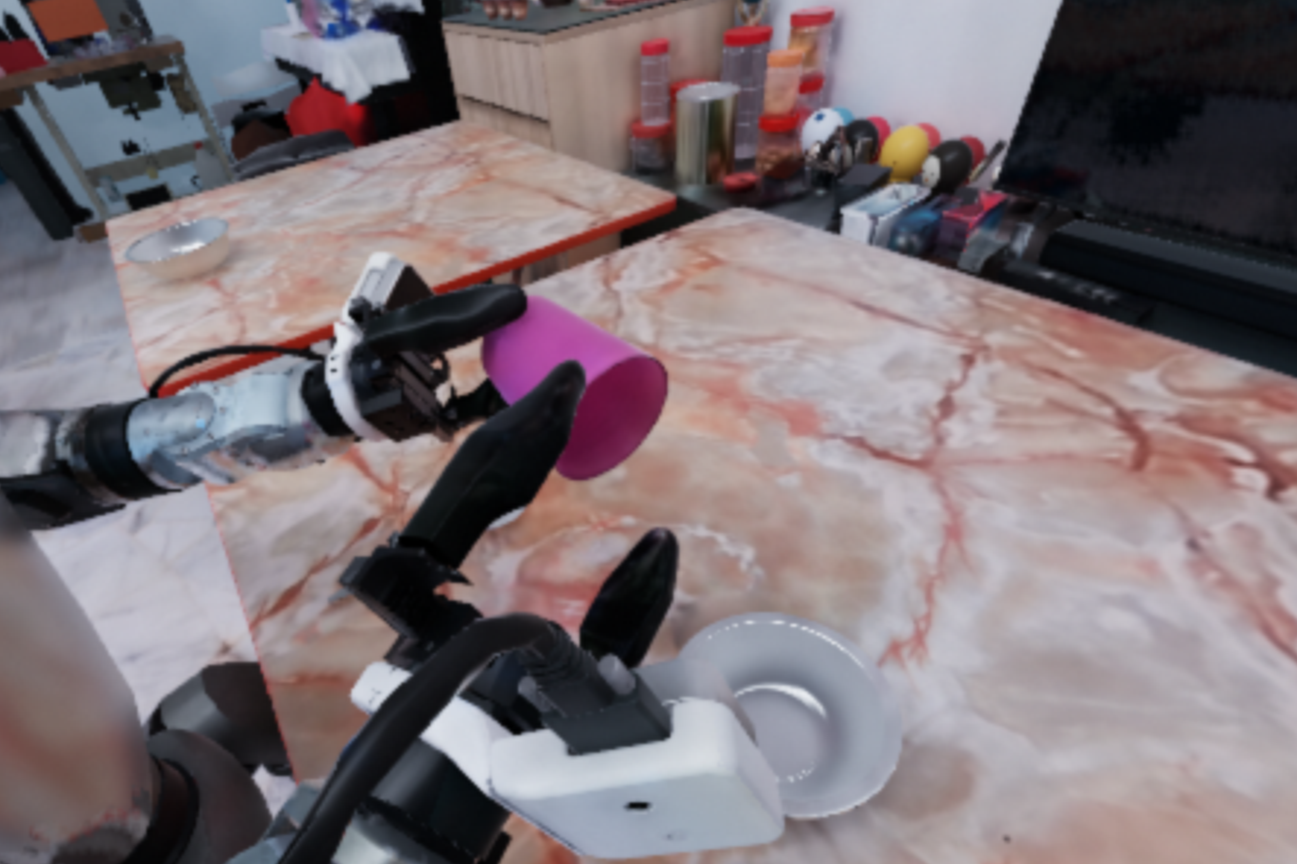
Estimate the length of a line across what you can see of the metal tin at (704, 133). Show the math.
True span ≈ 14.3 cm
Edge pixels: (676, 133), (737, 133)
Apparent span = 737 - 676 = 61 px
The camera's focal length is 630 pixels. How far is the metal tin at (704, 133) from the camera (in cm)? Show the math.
Distance from the camera = focal length · true span / apparent span = 630 · 14.3 / 61 = 147.7 cm
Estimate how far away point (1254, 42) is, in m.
0.823
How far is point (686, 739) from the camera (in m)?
0.124
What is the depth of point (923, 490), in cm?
51.6
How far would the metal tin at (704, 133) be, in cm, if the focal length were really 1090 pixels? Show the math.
Distance from the camera = focal length · true span / apparent span = 1090 · 14.3 / 61 = 255.5 cm
